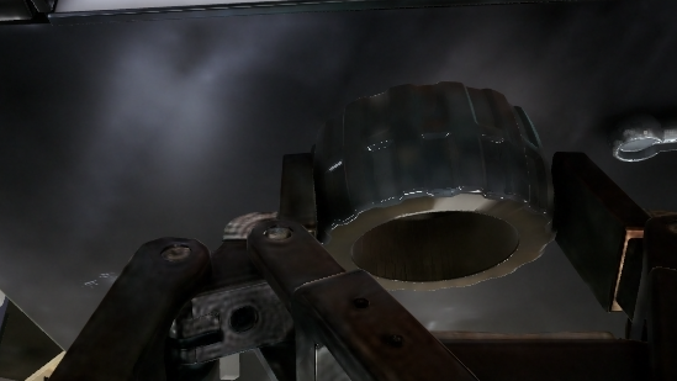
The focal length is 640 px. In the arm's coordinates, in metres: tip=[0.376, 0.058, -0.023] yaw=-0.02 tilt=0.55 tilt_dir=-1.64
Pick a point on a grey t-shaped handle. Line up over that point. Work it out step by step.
Grey t-shaped handle: pixel (652, 133)
Spot straight below the gripper: (409, 62)
Error right in the picture ≈ 0.082 m
Error up in the picture ≈ -0.028 m
Picture right, in the arm's axes = (cos(yaw), sin(yaw)) = (cos(-0.02), sin(-0.02)) = (1.000, -0.020)
Picture up, in the arm's axes = (-sin(yaw), cos(yaw)) = (0.020, 1.000)
Move = error right × picture right + error up × picture up = 0.082 × (1.000, -0.020) + (-0.028) × (0.020, 1.000) = (0.081, -0.030) m
New position = tip + move = (0.376, 0.058) + (0.081, -0.030) = (0.457, 0.028) m
Length of the move = √(0.081² + (-0.030)²) = 0.086 m
Lined up before the move (within 0.02 m)? 0.086 ≥ 0.02, so no
